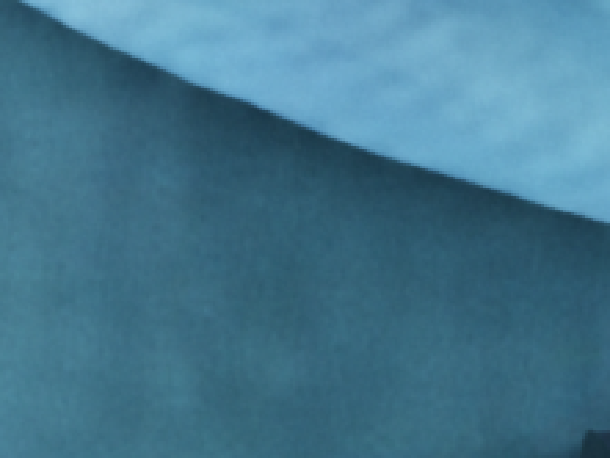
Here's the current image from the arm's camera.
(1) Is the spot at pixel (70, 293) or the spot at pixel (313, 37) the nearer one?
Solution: The spot at pixel (313, 37) is in front.
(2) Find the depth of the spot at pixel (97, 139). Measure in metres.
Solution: 0.303 metres.
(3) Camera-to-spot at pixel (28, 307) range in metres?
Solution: The depth is 0.308 metres.
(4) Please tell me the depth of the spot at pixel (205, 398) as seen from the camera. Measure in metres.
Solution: Estimated at 0.314 metres.
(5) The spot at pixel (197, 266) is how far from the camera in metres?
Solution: Looks like 0.309 metres.
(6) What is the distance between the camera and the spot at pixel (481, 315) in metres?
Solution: 0.314 metres.
